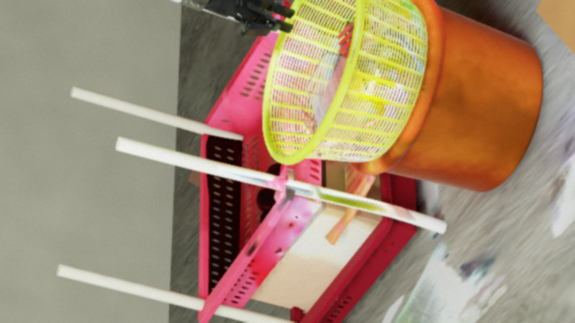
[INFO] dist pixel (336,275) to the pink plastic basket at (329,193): 0.33 m
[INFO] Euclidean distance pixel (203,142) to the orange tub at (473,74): 0.94 m
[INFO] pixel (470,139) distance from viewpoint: 3.26 m
